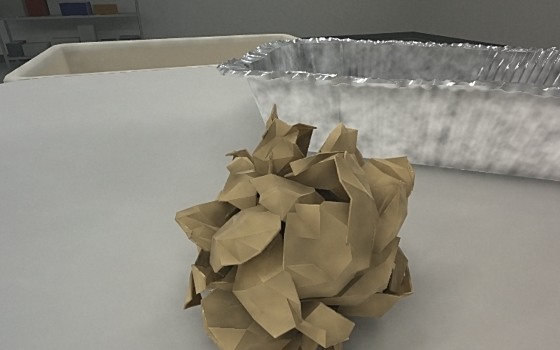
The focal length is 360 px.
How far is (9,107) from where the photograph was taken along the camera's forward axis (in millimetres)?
300

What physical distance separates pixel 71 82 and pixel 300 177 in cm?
37.9

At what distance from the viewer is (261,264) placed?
0.256 ft

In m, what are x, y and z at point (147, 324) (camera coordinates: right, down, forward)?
(-0.039, 0.044, 0.106)

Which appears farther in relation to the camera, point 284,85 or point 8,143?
point 8,143

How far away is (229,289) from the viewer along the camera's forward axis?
85mm

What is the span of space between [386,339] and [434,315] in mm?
19

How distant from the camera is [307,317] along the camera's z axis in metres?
0.079

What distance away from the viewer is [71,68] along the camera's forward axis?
673 mm

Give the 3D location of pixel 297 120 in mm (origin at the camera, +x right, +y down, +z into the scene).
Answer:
(10, -31, 207)

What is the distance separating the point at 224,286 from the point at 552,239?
0.435 feet

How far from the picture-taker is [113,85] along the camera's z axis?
14.51 inches

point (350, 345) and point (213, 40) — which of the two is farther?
point (213, 40)

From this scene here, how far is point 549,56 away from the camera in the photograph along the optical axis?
0.858ft

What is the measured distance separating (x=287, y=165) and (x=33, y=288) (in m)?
0.097

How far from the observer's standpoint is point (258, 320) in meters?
0.081

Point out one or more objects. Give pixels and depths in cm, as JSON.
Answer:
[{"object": "brown crumpled paper ball", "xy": [306, 249], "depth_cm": 7.6}]

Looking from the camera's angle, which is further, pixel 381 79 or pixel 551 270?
pixel 381 79
